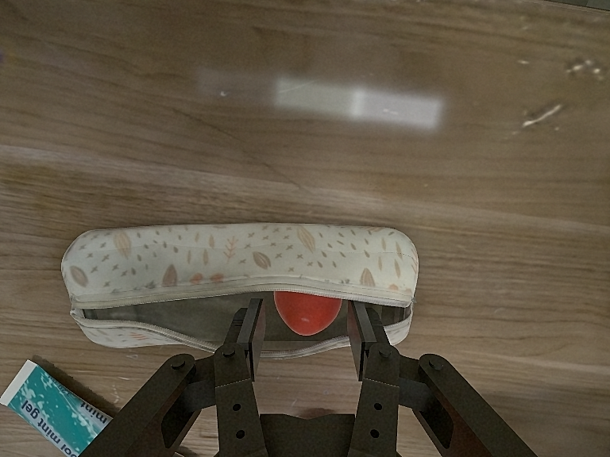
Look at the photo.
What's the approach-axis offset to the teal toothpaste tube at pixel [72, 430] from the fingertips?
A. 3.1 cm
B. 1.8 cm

B

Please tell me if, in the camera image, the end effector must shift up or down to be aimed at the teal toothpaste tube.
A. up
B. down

B

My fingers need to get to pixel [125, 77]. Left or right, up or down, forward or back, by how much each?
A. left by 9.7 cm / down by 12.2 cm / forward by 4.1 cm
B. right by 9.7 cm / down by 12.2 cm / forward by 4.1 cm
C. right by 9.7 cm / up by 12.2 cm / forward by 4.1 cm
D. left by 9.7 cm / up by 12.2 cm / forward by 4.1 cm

D

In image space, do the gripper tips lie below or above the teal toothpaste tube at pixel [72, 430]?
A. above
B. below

A

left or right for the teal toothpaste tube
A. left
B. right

A

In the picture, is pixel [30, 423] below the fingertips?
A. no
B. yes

B

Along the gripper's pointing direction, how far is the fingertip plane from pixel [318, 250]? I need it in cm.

1.5 cm

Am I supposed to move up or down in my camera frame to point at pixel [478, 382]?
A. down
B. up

A

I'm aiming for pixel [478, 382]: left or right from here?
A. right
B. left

A

